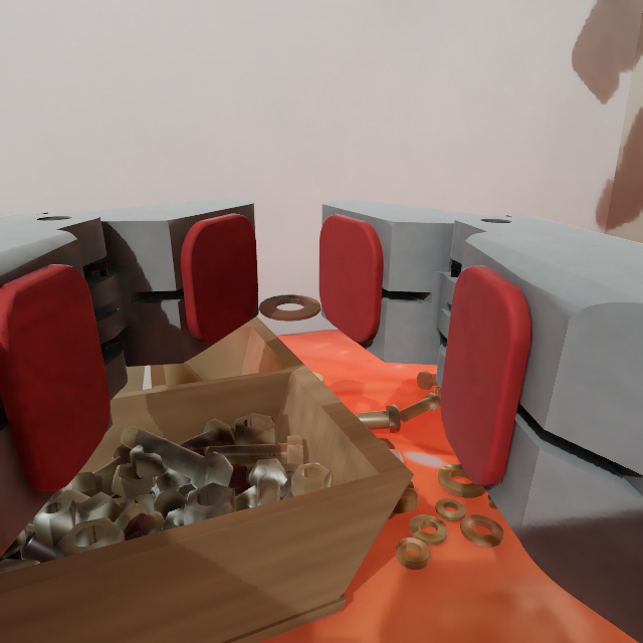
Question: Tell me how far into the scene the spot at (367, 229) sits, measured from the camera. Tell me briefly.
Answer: Estimated at 0.101 m.

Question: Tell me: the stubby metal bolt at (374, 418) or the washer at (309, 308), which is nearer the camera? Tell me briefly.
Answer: The washer, I think.

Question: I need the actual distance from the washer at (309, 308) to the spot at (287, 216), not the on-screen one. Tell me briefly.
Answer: ~0.225 m

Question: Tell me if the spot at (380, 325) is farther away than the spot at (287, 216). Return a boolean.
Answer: False

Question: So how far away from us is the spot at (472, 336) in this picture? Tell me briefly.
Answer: Close to 0.064 m.

